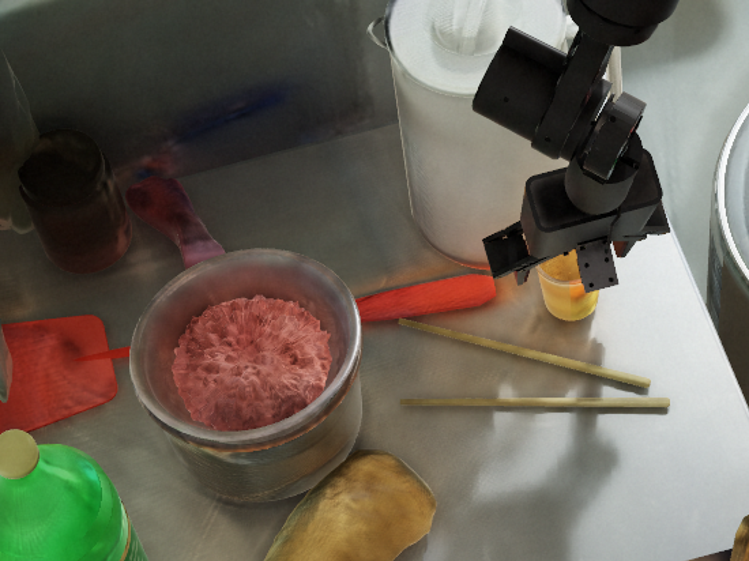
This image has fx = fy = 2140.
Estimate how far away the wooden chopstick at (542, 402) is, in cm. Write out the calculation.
Real span ≈ 22.3 cm
Edges: (400, 402), (669, 402)
Apparent span = 669 − 400 = 269 px
Depth = focal length × real span / apparent span = 2140 × 22.3 / 269 = 177.4 cm
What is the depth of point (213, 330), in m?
1.709
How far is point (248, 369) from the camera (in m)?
1.674
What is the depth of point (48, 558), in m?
1.444
